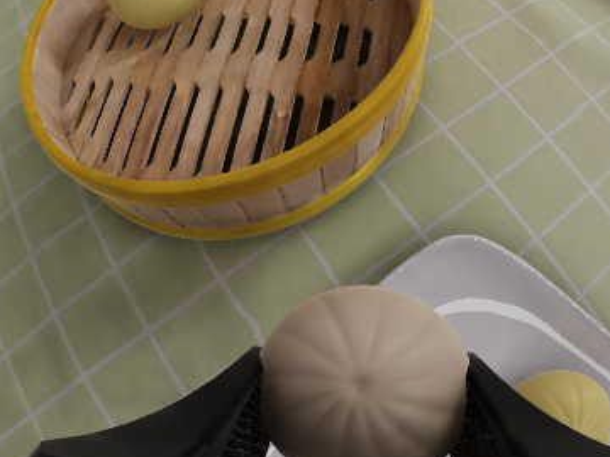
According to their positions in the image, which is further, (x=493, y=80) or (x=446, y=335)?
(x=493, y=80)

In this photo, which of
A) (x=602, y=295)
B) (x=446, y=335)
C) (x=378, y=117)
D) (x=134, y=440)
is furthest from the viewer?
(x=602, y=295)

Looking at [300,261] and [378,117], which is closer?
[378,117]

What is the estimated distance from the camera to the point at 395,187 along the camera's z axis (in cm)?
23.0

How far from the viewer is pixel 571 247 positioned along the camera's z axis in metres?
0.211

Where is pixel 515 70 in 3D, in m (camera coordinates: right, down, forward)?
(0.125, -0.096, 0.243)

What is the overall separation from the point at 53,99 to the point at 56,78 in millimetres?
17

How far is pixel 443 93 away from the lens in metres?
0.242

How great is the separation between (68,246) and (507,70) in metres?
0.278

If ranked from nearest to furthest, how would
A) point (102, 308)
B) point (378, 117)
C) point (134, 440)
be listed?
point (134, 440), point (378, 117), point (102, 308)

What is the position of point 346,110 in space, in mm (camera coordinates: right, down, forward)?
(19, -57, 215)

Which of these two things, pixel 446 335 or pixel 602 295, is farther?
pixel 602 295

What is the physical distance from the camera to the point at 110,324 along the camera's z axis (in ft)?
0.741

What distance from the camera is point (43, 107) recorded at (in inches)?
8.34

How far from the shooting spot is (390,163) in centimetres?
23.4

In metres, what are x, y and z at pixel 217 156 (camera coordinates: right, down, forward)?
(-0.042, -0.034, 0.215)

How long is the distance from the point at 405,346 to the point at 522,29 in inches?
9.82

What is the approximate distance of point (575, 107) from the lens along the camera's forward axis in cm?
23.2

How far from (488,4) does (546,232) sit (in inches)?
6.22

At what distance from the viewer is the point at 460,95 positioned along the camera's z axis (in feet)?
0.791

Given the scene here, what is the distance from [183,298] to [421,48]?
0.164 meters

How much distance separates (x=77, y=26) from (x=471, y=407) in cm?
29.5

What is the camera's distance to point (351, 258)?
223 mm
